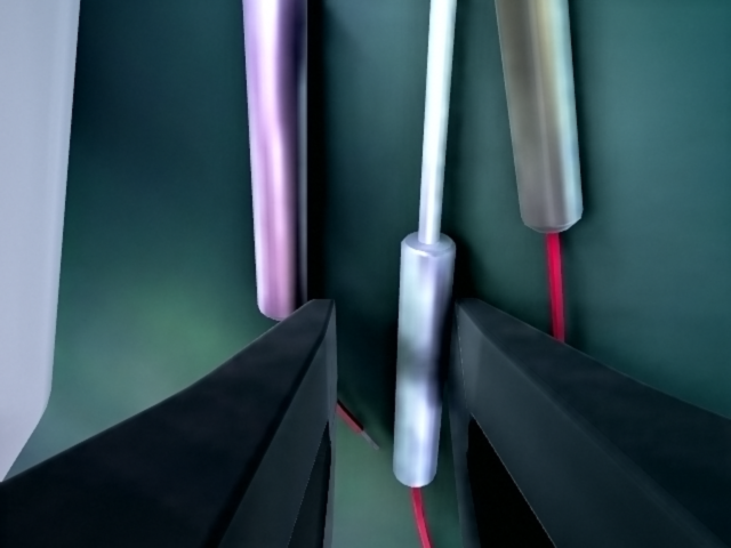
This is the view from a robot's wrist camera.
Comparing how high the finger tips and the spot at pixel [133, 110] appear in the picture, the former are lower.
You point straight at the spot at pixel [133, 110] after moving 3 cm to the left and 3 cm up.
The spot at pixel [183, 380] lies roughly 3 cm from the fingertips.
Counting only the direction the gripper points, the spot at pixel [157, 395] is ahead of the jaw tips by 1 cm.
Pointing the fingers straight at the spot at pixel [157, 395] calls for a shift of 4 cm to the left and 2 cm down.
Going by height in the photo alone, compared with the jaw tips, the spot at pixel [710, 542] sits lower.
